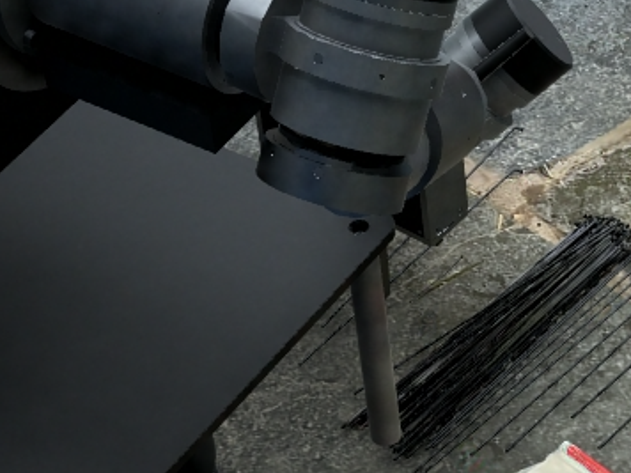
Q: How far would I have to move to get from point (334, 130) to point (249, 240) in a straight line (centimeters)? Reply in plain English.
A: Roughly 39 cm in a straight line.
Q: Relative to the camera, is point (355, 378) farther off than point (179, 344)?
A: Yes
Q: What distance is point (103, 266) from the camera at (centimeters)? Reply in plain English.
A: It's 178 cm away.
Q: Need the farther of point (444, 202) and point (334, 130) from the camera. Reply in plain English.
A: Point (444, 202) lies farther out.
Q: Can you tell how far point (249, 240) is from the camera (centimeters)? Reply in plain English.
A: Looks like 179 cm.
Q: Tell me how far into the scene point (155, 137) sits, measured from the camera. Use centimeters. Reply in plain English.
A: Point (155, 137) sits about 186 cm away.
